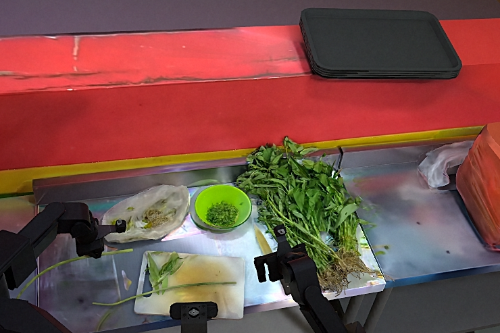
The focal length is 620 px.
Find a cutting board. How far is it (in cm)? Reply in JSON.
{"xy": [211, 268], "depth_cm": 186.2}
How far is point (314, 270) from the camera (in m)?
1.51
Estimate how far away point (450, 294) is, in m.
2.54
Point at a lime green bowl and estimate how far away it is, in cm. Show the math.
Location: (202, 209)
Endpoints: (194, 206), (252, 206)
Size in pixels = 252 - 194 = 58 px
True size ≈ 18.2 cm
Depth = focal length * true size / size in pixels = 620 * 18.2 / 58 = 194.6 cm
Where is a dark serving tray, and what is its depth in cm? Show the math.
Location: (355, 33)
Endpoints: (307, 38), (449, 41)
Size in pixels = sqrt((449 - 307)^2 + (41 - 38)^2) = 142 px
True size ≈ 47.7 cm
Depth = focal length * true size / size in pixels = 620 * 47.7 / 142 = 208.3 cm
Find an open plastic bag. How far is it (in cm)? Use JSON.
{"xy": [140, 227], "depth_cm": 195.3}
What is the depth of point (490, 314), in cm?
248.9
